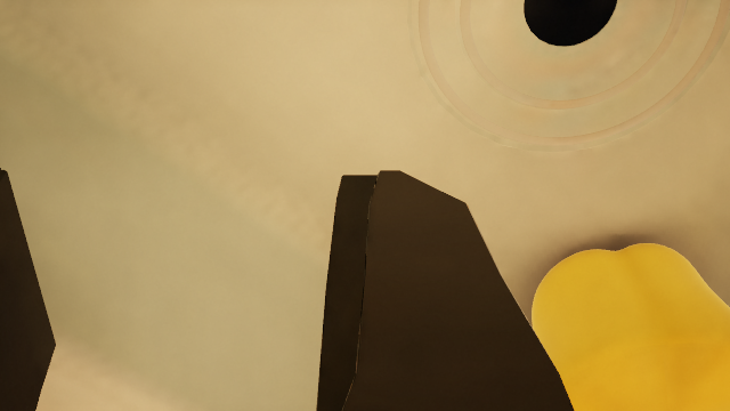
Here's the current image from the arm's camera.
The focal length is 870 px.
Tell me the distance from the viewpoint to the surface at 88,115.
6.6 in
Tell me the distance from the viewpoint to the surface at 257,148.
7.2 in
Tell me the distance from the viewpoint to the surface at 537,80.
6.9 in
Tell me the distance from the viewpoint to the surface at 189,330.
6.1 in
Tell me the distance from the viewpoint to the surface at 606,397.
6.3 in
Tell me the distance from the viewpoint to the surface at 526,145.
7.2 in
